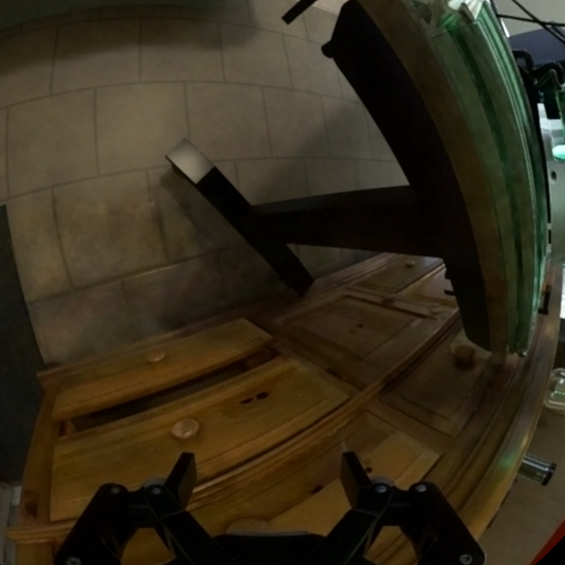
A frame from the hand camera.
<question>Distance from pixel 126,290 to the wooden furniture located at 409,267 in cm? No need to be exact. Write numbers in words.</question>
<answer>One hundred three centimetres.</answer>
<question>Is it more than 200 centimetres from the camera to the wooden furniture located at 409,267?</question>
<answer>No.</answer>
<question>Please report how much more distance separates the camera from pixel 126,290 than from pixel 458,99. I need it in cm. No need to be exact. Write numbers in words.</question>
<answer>Fifty-eight centimetres.</answer>
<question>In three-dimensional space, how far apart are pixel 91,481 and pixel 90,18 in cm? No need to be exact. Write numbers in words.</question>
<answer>One hundred twenty-two centimetres.</answer>
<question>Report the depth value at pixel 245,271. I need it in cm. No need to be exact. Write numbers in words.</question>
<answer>Ninety-three centimetres.</answer>
